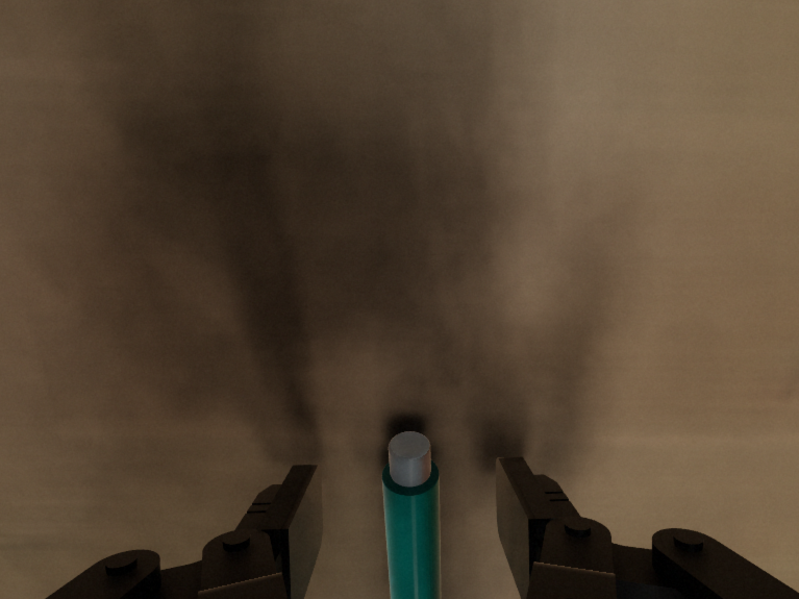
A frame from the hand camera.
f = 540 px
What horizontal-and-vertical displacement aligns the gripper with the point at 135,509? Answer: left by 0.083m, then down by 0.012m
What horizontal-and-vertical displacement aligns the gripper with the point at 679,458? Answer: right by 0.081m, then up by 0.004m
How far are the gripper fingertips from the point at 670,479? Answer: about 0.082m
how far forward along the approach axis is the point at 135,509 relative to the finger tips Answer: about 0.023m
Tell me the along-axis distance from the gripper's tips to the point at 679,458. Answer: about 0.017m
